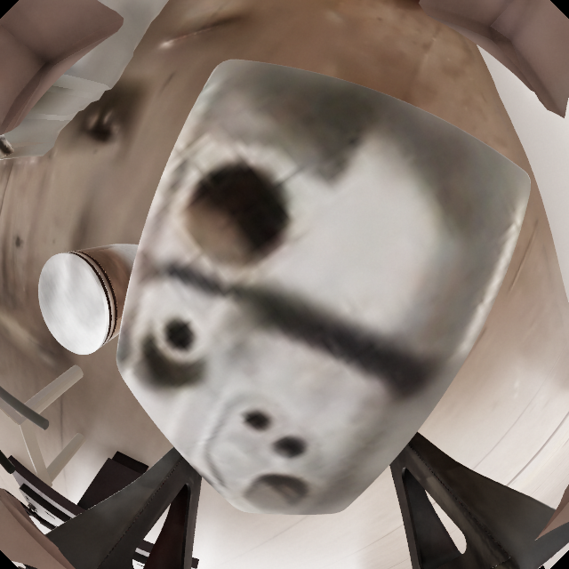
[request] Farther one, point (87, 81) or the grey metal casting located at (356, 207)?
[reply] point (87, 81)
[request] Farther one, point (356, 465) or point (145, 555)?
[reply] point (145, 555)
[request] How far apart are point (145, 555) and point (342, 214) in real space, point to point? I need it in inches.
[reply] 12.4 inches
[request] What distance is there between point (356, 465) and the grey metal casting located at (356, 207)? I need it in inches.
[reply] 2.9 inches
[request] Is point (342, 214) nearer than 5 inches to the camera or not?
[reply] yep
[request] How far is it from point (87, 81) over to point (399, 250)? I need it in inches.
[reply] 9.6 inches
[request] How far is point (190, 298) from where the picture was taken? I need it in inches.
[reply] 2.3 inches
[request] I want to know how far point (190, 298) is from point (268, 448). I need it in inches.
[reply] 1.9 inches
